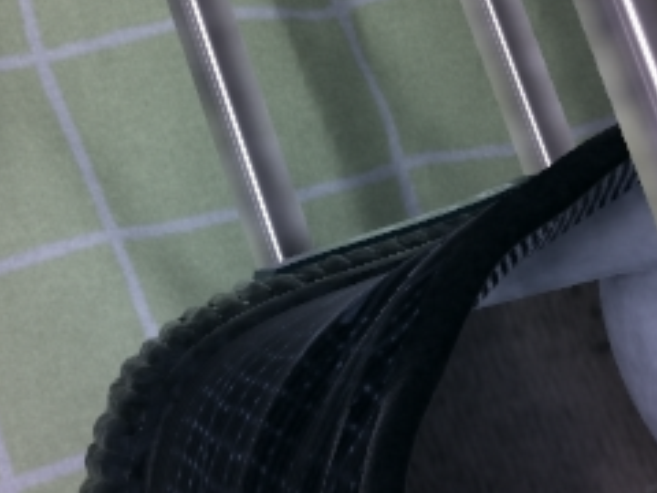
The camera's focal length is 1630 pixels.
Which one is more distant from the lens: the spot at (x=390, y=47) or the spot at (x=600, y=450)? Use a full sentence.
Of the spot at (x=390, y=47) and the spot at (x=600, y=450), the more remote from the camera is the spot at (x=390, y=47).
What's the depth to the spot at (x=368, y=23)? Use m. Use a full sentence.
The spot at (x=368, y=23) has a depth from the camera of 0.406 m.
How far away from the viewer does the spot at (x=461, y=72) sit? Use m. Use a full sentence.
The spot at (x=461, y=72) has a depth from the camera of 0.410 m.
What's the z-distance of the spot at (x=36, y=190) from the camera? Use m. Use a full sentence.
From the viewpoint of this photo, the spot at (x=36, y=190) is 0.368 m away.
0.7 m: is the spot at (x=160, y=269) farther than that from the camera? (yes/no)
No
At what distance from the camera does the spot at (x=496, y=56) appear? Use m. Use a full sentence.
The depth of the spot at (x=496, y=56) is 0.336 m.
How far would I have to move to get from the spot at (x=36, y=190) to the spot at (x=496, y=56) in a straight line? Use m. Use a full sentence.
The distance from the spot at (x=36, y=190) to the spot at (x=496, y=56) is 0.109 m.
